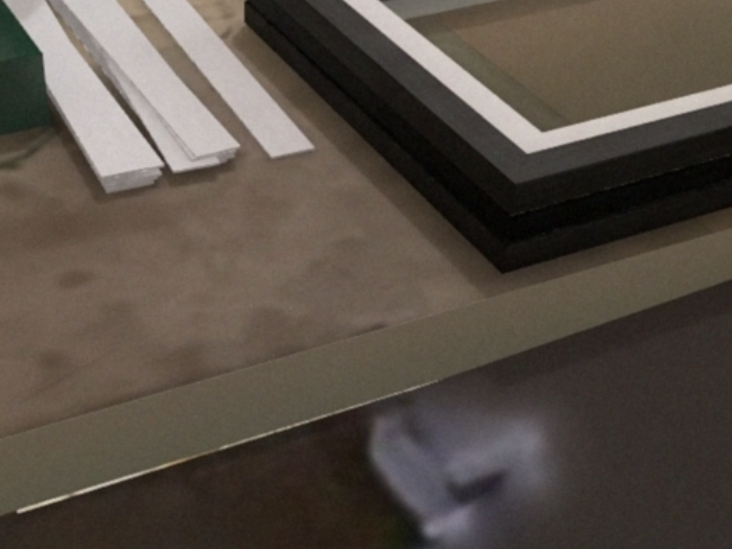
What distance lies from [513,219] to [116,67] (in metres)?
0.30

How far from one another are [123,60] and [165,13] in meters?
0.09

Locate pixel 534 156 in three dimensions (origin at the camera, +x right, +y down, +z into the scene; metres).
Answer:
(0.085, -0.060, 0.718)

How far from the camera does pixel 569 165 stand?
28.05 inches

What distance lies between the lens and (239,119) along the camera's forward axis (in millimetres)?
842

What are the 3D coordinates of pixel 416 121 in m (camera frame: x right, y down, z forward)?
(0.027, -0.083, 0.768)

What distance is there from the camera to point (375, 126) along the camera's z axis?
2.658 feet

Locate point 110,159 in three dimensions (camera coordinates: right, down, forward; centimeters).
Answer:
(-14.1, -6.4, 77.6)

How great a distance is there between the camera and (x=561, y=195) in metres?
0.72

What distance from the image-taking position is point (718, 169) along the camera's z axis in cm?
76.8

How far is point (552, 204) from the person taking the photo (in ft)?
2.36

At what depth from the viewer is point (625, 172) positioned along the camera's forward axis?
73.0cm

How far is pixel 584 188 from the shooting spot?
0.72 m

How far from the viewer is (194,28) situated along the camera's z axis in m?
0.93
